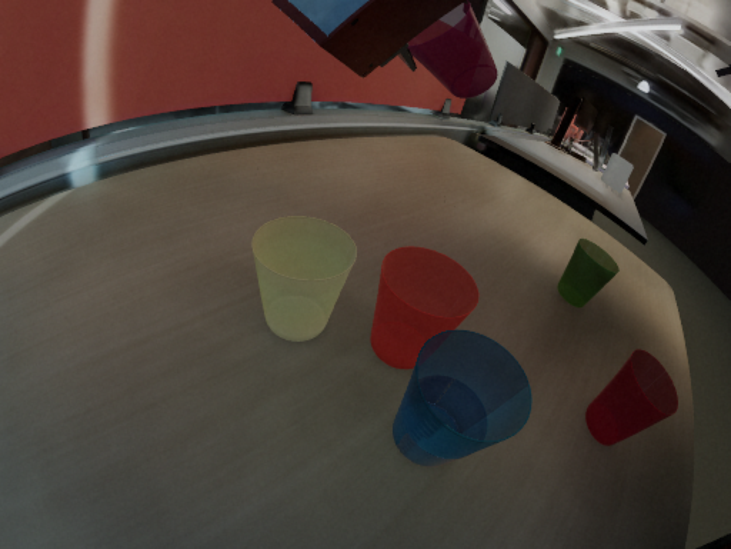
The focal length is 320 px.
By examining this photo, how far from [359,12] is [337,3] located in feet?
0.039

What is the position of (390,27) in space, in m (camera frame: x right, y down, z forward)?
(0.013, -0.131, 0.134)

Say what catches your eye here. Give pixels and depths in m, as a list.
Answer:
- orange-red plastic cup (410, 302): 0.290 m
- green plastic cup (583, 270): 0.368 m
- dark red plastic cup (620, 415): 0.204 m
- yellow plastic cup (301, 286): 0.204 m
- blue plastic cup (446, 389): 0.213 m

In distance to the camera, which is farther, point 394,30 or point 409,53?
point 409,53

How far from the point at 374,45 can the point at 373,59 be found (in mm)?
17

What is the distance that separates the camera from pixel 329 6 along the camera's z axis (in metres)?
0.107

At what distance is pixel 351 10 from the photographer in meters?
0.106

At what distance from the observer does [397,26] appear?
0.449ft

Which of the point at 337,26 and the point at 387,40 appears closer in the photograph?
the point at 337,26

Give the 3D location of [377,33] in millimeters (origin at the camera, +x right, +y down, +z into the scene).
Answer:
(6, -126, 133)

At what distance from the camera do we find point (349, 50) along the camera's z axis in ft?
0.441

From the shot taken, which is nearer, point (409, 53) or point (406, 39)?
point (406, 39)

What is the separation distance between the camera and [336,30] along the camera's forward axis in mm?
111

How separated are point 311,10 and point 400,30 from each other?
5.9 cm

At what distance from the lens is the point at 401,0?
113 mm

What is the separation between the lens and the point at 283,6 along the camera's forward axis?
11.1cm

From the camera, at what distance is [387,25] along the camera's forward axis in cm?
13.0
